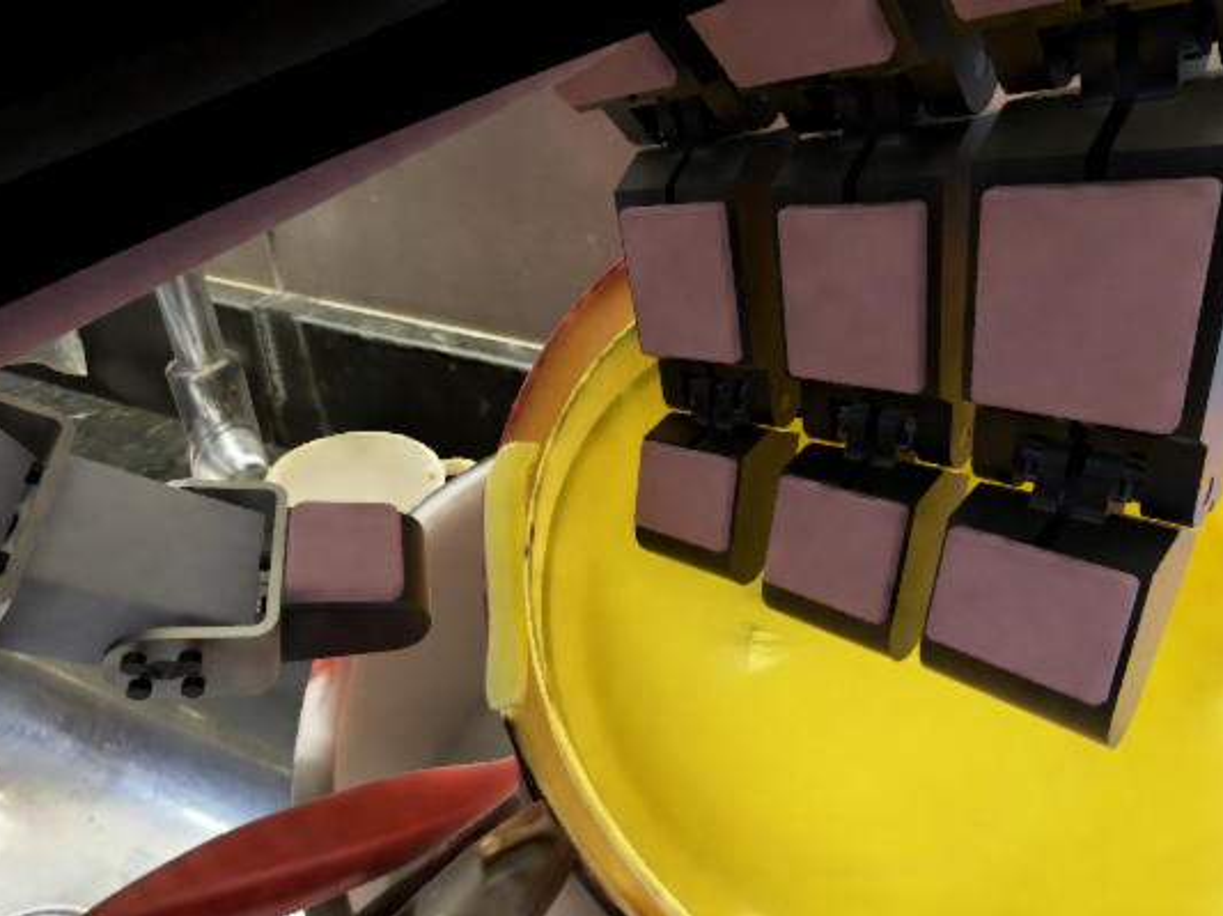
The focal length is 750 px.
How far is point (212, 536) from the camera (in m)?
0.137
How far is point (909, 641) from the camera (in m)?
0.133
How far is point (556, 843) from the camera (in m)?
0.137
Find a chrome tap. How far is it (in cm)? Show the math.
Pixel: (203, 368)
Opposite edges: (167, 368), (224, 348)
Span in the image = √((224 - 167)² + (368 - 348)²) = 60 px
Actual span ≈ 3.0 cm
Depth = focal length · actual span / span in the image = 750 · 3.0 / 60 = 37.5 cm
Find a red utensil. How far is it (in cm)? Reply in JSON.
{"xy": [402, 834], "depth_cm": 15.3}
